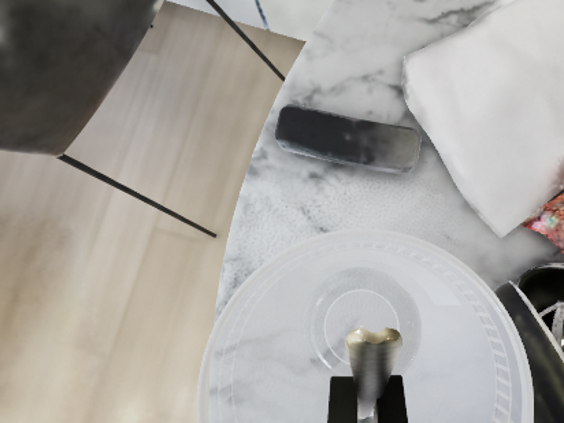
Q: Camera-to-point (x=122, y=4) range? Write numbers in words.
A: five hundred ninety-three millimetres
Q: Between the white napkin located at (x=500, y=122) and the teaspoon located at (x=375, y=351), what's closest to the camera?
A: the teaspoon
Q: Length of the straight line joining the white napkin located at (x=500, y=122) and point (x=15, y=21)? Write numbers in words.
A: five hundred eight millimetres
Q: At what distance from the camera does point (x=158, y=285) appear? Write numbers in words.
A: one thousand ninety-six millimetres
Q: Is point (x=15, y=21) or is point (x=233, y=196) the farther one from the camera?
A: point (x=233, y=196)
Q: For this image, is the camera closer to point (x=115, y=325) or not, when compared with point (x=520, y=196)?
A: no
Q: Give me the range from the camera to point (x=218, y=245). Write numbers in words.
A: one thousand seventy-six millimetres
